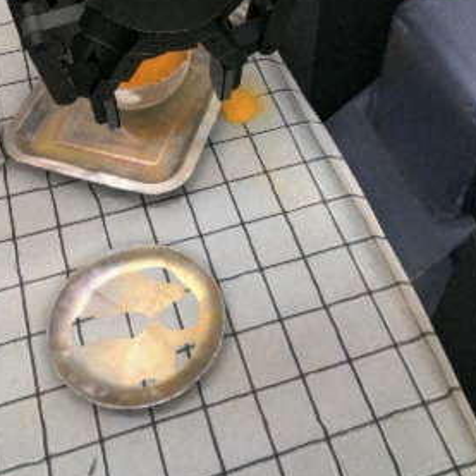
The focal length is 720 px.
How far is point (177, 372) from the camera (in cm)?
54.6
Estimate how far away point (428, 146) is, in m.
0.793
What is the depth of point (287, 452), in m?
0.509
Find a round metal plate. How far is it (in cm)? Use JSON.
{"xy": [150, 356], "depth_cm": 55.4}
